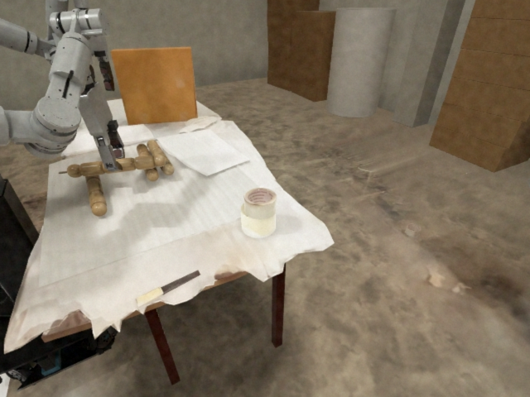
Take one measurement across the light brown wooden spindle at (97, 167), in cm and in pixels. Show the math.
Actual size ≈ 36.2 cm
Edge pixels: (58, 172), (165, 160)
Size in pixels = √((165 − 58)² + (172 − 160)²) = 108 px
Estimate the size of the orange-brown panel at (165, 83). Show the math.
Actual size ≈ 39.1 cm
Edge pixels: (119, 88), (194, 80)
Size in pixels = √((194 − 119)² + (88 − 80)²) = 75 px
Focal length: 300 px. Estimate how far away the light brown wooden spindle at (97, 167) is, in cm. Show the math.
Distance = focal length × actual size / size in pixels = 300 × 36.2 / 108 = 100.6 cm
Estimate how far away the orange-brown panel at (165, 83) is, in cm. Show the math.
Distance = focal length × actual size / size in pixels = 300 × 39.1 / 75 = 156.4 cm
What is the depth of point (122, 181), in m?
1.152
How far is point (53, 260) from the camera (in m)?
0.804
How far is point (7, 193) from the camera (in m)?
0.959
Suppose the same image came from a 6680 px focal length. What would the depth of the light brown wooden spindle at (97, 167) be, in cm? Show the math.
Distance = focal length × actual size / size in pixels = 6680 × 36.2 / 108 = 2239.0 cm
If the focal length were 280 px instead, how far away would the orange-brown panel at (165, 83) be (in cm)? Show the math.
Distance = focal length × actual size / size in pixels = 280 × 39.1 / 75 = 146.0 cm
